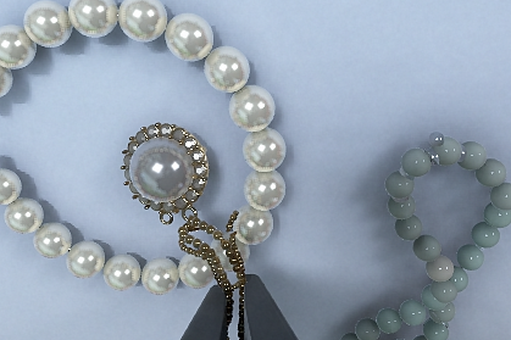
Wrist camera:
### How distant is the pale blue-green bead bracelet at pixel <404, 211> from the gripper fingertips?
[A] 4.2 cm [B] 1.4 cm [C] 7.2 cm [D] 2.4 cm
A

